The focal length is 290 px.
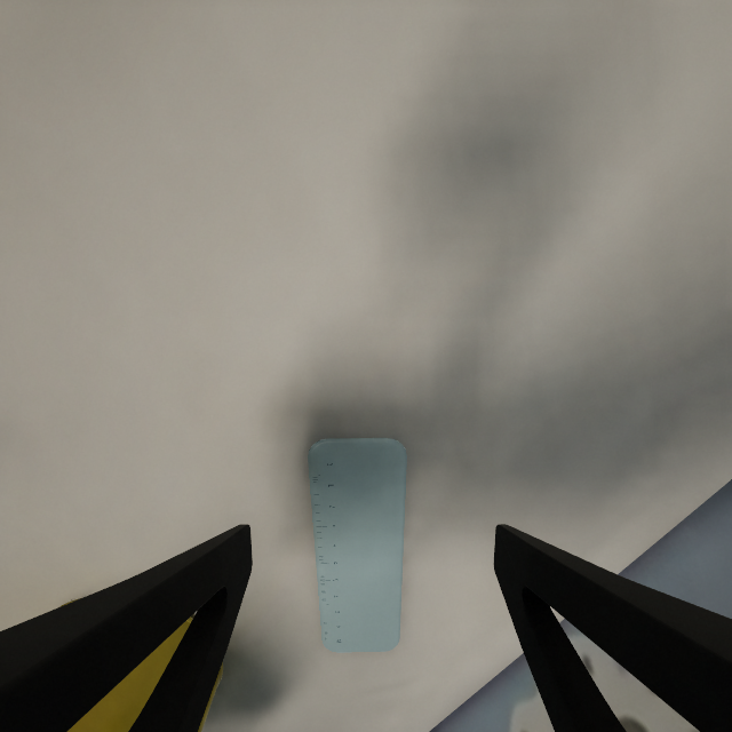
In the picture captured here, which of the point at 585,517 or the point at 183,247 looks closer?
the point at 183,247

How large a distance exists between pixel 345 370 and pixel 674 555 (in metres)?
0.162

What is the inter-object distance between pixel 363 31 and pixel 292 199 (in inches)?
1.73

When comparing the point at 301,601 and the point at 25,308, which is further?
the point at 301,601

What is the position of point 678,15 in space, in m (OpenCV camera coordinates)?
(0.080, -0.090, 0.075)

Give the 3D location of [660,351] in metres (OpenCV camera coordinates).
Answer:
(0.103, -0.005, 0.102)

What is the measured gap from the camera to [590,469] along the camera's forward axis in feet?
0.380

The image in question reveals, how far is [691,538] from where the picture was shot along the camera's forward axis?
123 mm

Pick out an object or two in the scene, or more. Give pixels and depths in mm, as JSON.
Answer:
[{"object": "light blue ruler", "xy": [372, 511], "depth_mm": 117}]

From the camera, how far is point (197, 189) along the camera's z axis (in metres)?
0.085

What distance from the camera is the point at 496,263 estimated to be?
3.63 inches

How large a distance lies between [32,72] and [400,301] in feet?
0.380

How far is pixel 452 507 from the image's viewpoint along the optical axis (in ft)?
0.395

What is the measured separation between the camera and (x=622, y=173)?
0.085 metres

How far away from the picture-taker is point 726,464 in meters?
0.116

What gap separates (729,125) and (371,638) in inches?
9.07

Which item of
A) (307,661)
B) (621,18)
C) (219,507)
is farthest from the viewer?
(307,661)

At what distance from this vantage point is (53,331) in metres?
0.097
